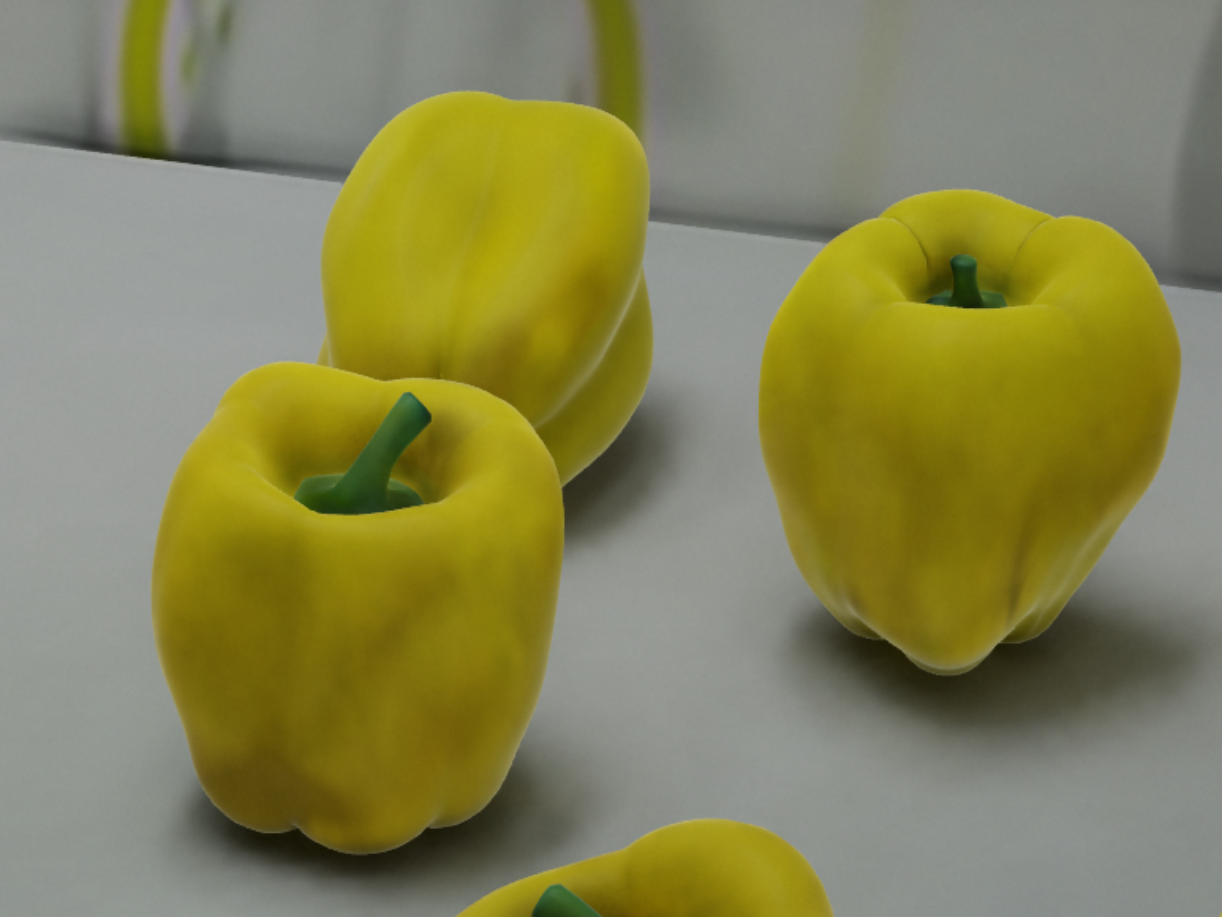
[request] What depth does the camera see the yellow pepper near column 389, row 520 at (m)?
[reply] about 0.874m
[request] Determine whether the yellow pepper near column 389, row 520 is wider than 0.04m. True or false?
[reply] true
